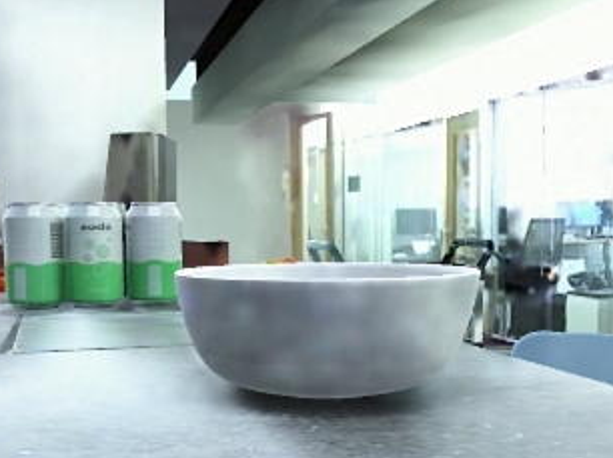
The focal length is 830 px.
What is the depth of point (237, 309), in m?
0.408
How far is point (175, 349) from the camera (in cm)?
63.8
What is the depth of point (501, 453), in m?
0.341
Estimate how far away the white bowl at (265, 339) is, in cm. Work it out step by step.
Actual size: about 14.5 cm
Opposite edges: (188, 330), (466, 330)
Apparent size = 466 - 188 = 278 px
Depth = focal length * actual size / apparent size = 830 * 14.5 / 278 = 43.3 cm
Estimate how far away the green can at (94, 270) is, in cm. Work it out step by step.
Actual size: about 12.0 cm
Opposite edges: (94, 202), (94, 308)
Apparent size = 308 - 202 = 106 px
Depth = focal length * actual size / apparent size = 830 * 12.0 / 106 = 94.0 cm
